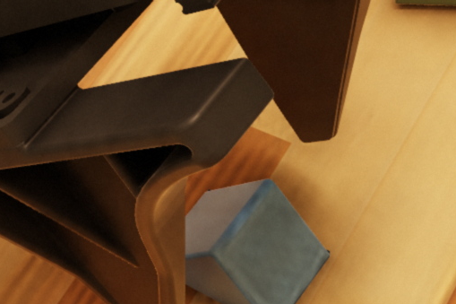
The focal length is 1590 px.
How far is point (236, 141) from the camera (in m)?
0.29
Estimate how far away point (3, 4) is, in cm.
33.6
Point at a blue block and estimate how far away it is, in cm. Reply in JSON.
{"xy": [253, 249], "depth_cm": 41.3}
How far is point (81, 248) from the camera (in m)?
0.38
